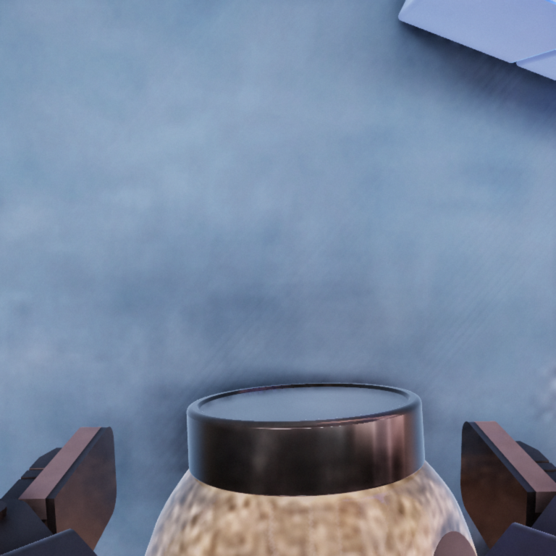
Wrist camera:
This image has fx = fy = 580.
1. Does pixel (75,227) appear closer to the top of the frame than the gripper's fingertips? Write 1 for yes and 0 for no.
1
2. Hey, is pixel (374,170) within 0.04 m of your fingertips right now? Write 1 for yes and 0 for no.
0
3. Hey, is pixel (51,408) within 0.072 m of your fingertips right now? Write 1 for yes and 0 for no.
0
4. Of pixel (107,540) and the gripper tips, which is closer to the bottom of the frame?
pixel (107,540)
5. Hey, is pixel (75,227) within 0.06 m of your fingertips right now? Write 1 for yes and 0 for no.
0
